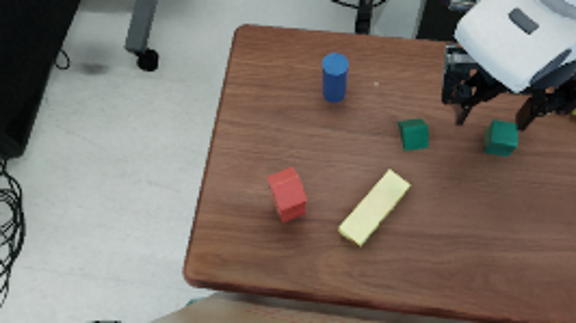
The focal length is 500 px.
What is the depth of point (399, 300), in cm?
52.7
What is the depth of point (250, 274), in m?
0.540
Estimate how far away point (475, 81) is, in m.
0.493
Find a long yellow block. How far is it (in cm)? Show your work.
Position in the image: (356, 230)
Endpoints: (348, 238), (399, 177)
Span in the image = √((399 - 348)² + (238 - 177)²) = 80 px
Physical span ≈ 9.0 cm
Depth = focal length × physical span / span in the image = 500 × 9.0 / 80 = 56.2 cm
